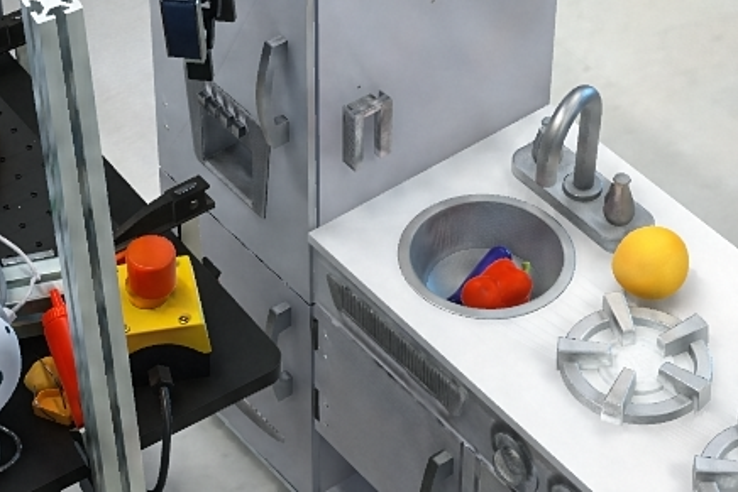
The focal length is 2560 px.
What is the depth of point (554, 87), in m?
3.224
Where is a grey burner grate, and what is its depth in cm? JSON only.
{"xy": [606, 379], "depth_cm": 223.5}
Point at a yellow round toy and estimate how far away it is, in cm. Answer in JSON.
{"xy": [645, 276], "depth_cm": 227.6}
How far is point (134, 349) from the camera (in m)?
1.881
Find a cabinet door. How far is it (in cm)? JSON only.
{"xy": [376, 442], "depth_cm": 247.1}
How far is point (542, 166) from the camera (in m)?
2.290
